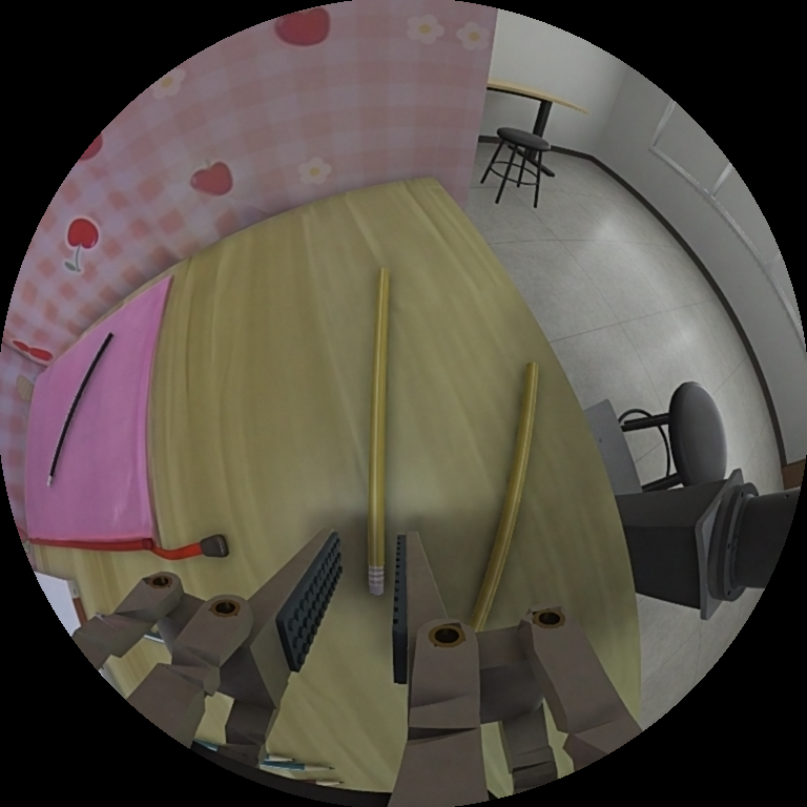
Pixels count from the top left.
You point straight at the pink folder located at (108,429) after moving 8.9in to the left and 1.5in up.
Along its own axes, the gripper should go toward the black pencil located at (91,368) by 11.5in to the left and 3.8in up.
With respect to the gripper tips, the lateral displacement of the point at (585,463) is 4.7in to the right.
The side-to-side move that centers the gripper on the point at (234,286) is 4.7in to the left.
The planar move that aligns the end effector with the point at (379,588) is 0.1in to the right and 1.1in down.
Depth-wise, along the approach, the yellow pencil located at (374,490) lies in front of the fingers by 1.3in.
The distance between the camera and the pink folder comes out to 5.3in.
